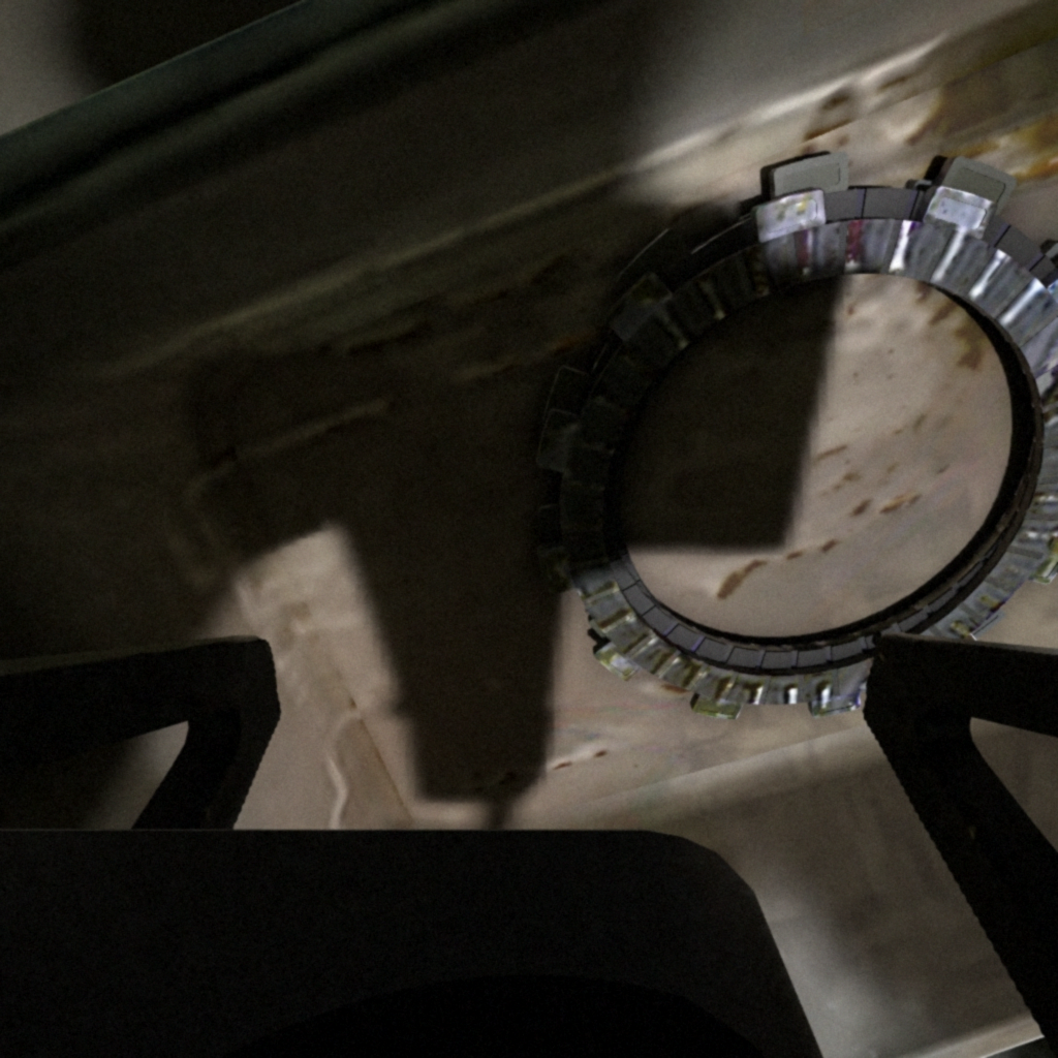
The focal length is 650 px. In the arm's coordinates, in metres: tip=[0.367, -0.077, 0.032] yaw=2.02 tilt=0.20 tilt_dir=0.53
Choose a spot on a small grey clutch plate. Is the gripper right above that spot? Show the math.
Small grey clutch plate: at (686, 313)
Where the gripper would land: (554, 530)
Offset right in the image: about 0.023 m
Offset up in the image: about 0.047 m
Image right, in the arm's axes = (cos(yaw), sin(yaw)) = (cos(2.02), sin(2.02)) = (-0.434, 0.901)
Image up, in the arm's axes = (-sin(yaw), cos(yaw)) = (-0.901, -0.434)
Move = offset right * image right + offset up * image up = 0.023 * (-0.434, 0.901) + 0.047 * (-0.901, -0.434) = (-0.052, 0.000) m
Target = tip + move = (0.367, -0.077) + (-0.052, 0.000) = (0.315, -0.077) m
Distance to move = sqrt((-0.052)^2 + 0.000^2) = 0.052 m
Lined up (within 0.02 m)? 0.052 >= 0.02, so no
